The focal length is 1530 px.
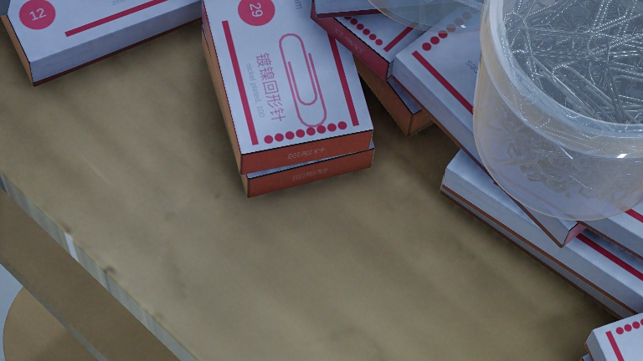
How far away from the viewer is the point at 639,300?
40.9cm

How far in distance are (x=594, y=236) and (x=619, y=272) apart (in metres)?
0.01

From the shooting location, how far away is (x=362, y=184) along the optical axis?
450mm

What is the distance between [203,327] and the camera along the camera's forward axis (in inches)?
16.90

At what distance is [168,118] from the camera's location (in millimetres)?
457

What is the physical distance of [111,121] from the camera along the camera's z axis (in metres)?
0.46

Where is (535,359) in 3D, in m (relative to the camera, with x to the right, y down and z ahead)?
(0.060, 0.050, 0.428)

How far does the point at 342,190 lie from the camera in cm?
44.9

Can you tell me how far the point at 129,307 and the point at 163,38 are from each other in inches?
3.30

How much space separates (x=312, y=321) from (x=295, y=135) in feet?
0.17

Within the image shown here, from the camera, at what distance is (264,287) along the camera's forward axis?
435 mm

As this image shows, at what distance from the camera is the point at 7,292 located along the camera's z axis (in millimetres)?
1433

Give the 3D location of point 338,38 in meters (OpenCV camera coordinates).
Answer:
(0.005, -0.040, 0.434)

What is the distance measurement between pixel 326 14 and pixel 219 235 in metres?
0.07

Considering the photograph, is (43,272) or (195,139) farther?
(43,272)

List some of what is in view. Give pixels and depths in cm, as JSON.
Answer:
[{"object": "paper clip carton", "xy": [264, 65], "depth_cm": 43.2}]

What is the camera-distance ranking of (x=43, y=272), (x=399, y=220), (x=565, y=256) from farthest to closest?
(x=43, y=272) > (x=399, y=220) > (x=565, y=256)
